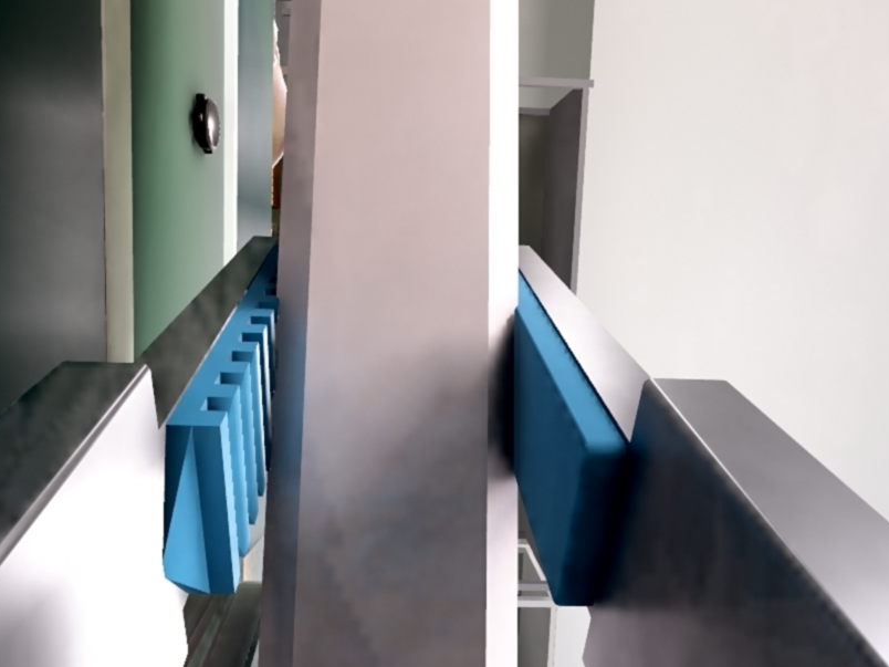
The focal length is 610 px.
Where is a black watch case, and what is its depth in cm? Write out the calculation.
Location: (204, 132)
Edges: (205, 94), (205, 153)
Apparent size = 153 - 94 = 59 px
Physical size: about 5.3 cm
Distance = focal length * physical size / apparent size = 610 * 5.3 / 59 = 54.8 cm
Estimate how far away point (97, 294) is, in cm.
35.9
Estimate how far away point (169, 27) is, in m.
0.48
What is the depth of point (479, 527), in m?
0.06
